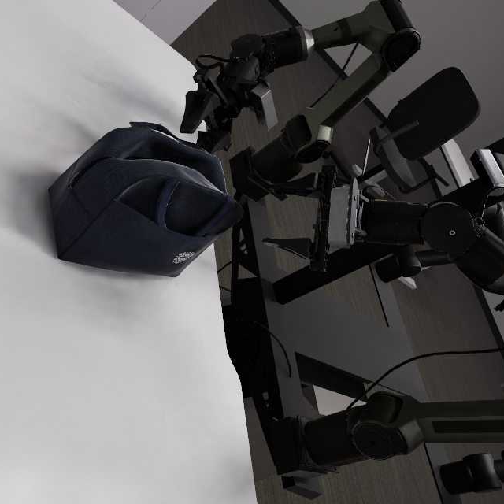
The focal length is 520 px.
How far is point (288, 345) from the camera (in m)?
1.052
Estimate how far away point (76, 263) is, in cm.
71.0
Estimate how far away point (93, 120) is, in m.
0.887
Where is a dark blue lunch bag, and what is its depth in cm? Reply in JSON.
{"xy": [138, 168], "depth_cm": 62.6}
